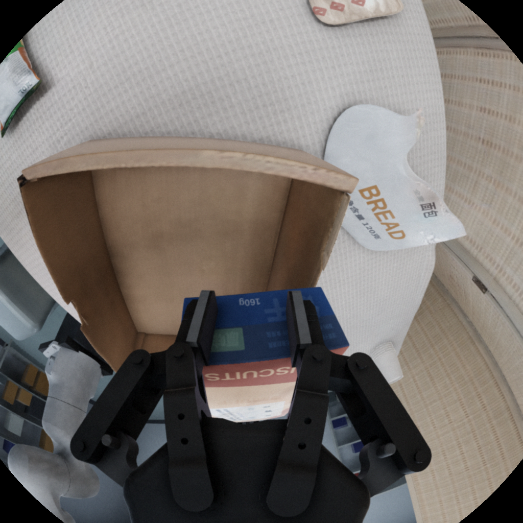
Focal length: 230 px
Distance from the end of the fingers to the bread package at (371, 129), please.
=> The Euclidean distance from the gripper fingertips to the bread package at (371, 129) is 0.21 m.
